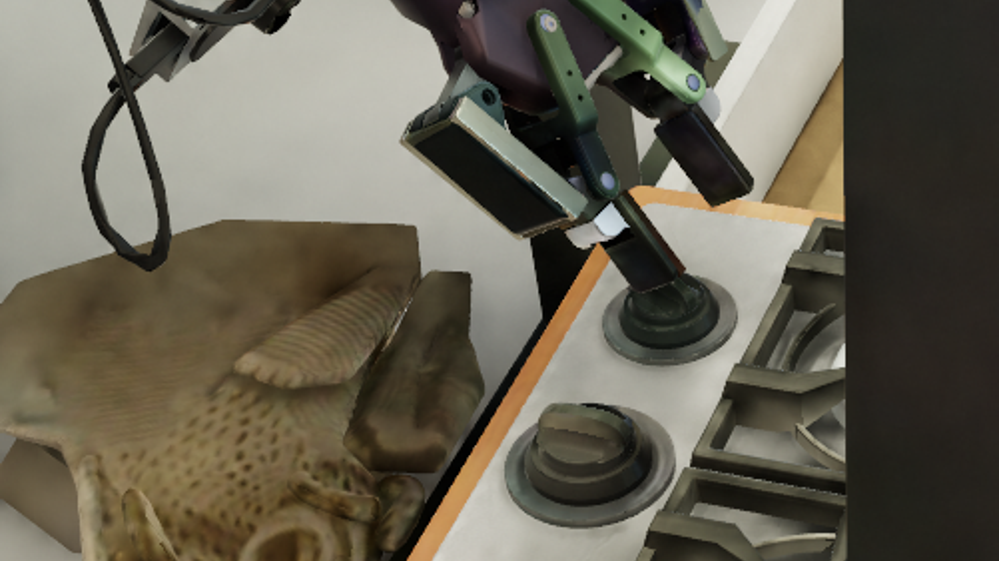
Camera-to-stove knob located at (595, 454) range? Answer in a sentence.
The stove knob located at (595, 454) sits about 0.971 m away.
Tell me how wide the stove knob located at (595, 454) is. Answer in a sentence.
My estimate is 0.043 m.
